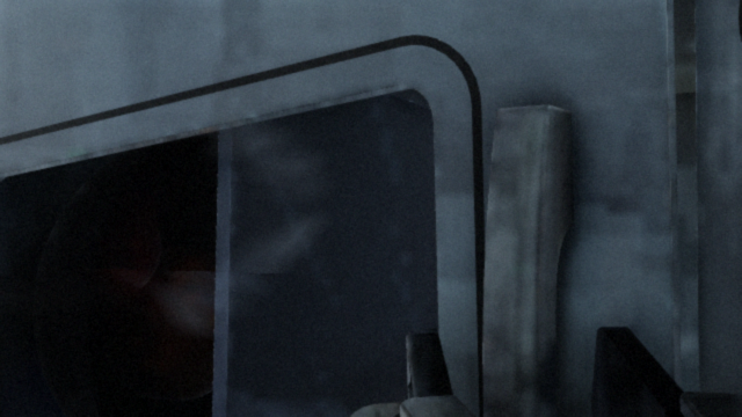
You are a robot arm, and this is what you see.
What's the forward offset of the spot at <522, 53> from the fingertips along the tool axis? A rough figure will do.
Approx. 4 cm.
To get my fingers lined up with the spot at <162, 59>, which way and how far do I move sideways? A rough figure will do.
Estimate: 9 cm left.
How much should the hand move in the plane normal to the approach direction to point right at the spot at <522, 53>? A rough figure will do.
The gripper should go 1 cm right and 6 cm up.
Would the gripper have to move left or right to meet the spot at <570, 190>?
Right, judging by the image.
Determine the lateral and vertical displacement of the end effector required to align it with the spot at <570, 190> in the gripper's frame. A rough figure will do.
To center the spot at <570, 190> on the tool axis, the gripper moves 2 cm right and 3 cm up.
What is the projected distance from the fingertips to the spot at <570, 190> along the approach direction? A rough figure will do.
Something like 2 cm.
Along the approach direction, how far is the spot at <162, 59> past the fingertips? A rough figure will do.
10 cm or so.
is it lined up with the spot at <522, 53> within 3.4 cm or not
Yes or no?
no
